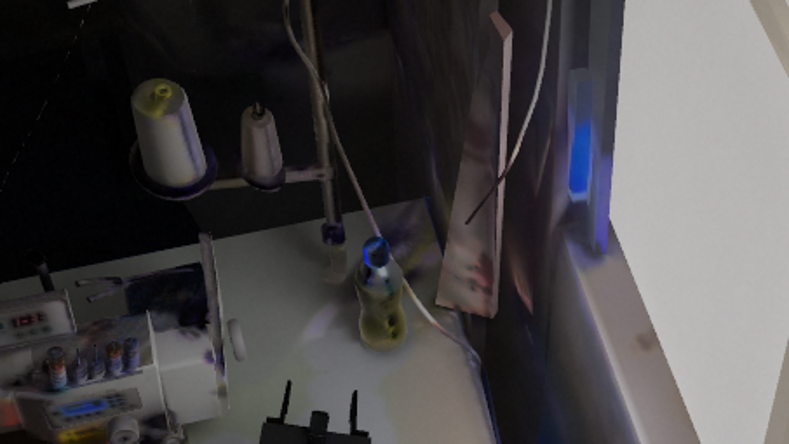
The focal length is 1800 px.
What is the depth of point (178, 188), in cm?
276.5
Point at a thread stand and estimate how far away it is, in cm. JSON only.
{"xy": [310, 28], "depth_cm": 257.8}
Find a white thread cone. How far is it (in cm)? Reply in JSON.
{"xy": [157, 136], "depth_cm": 267.0}
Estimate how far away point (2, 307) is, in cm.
262.1
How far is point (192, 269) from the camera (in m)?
2.746
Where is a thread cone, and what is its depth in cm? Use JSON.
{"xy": [260, 152], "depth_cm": 273.7}
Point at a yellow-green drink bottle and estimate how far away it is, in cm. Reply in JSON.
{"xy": [389, 336], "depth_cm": 291.4}
